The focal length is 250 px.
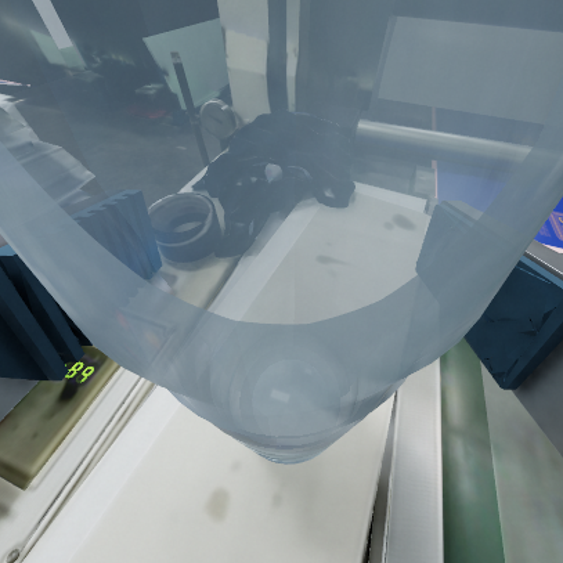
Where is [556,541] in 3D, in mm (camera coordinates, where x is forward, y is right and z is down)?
(191, 208, 190)

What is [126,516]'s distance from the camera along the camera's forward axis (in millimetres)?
191

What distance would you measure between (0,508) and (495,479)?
379mm

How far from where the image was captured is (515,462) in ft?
0.712

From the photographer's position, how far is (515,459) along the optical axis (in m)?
0.218

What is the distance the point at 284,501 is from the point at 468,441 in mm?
168

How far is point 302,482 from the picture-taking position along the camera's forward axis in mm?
194

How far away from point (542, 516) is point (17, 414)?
1.436ft

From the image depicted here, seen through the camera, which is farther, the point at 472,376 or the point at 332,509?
the point at 472,376

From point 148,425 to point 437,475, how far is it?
22.2 centimetres

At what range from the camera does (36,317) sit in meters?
0.047

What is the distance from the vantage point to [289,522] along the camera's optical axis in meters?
0.183

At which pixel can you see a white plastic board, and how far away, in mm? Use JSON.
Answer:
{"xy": [109, 475], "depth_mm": 206}

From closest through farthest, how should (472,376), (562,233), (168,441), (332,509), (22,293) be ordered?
(22,293), (332,509), (168,441), (472,376), (562,233)

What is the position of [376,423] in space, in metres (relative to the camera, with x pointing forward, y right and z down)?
(0.209, 0.081, 0.110)

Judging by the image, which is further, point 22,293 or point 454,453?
point 454,453

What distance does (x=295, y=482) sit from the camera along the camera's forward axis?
0.194 m

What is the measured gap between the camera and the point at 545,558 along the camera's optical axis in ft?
0.616
